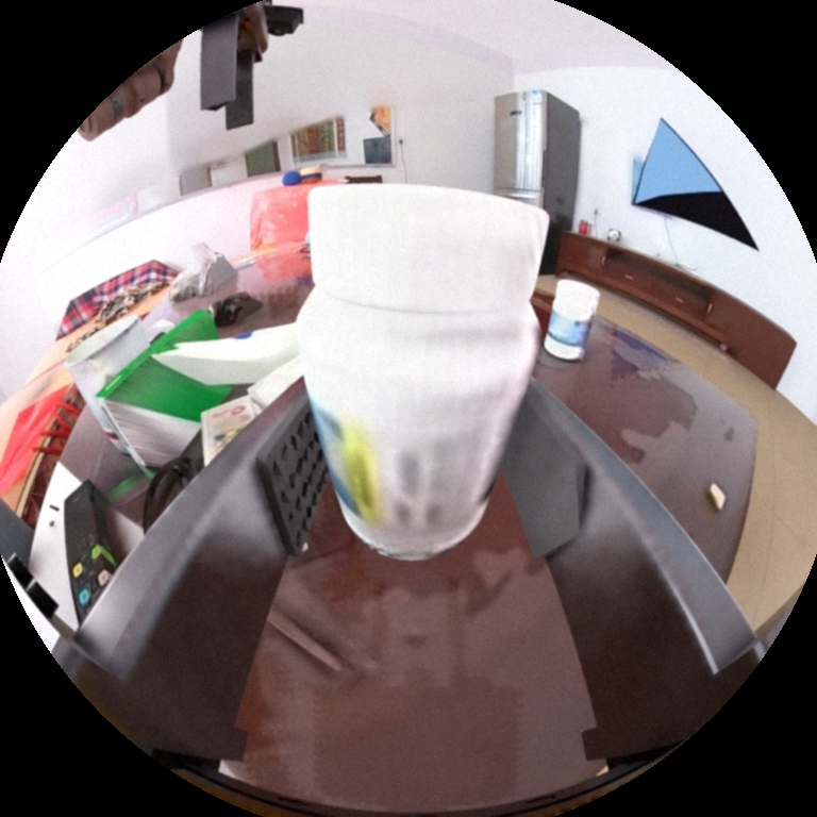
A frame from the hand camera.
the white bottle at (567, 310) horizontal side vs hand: Right
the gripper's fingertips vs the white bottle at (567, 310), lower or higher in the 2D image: Lower
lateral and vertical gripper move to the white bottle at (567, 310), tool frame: Right by 14.6 centimetres, up by 1.6 centimetres
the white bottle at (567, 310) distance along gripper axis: 18.5 centimetres
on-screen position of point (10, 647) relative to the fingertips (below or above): Below
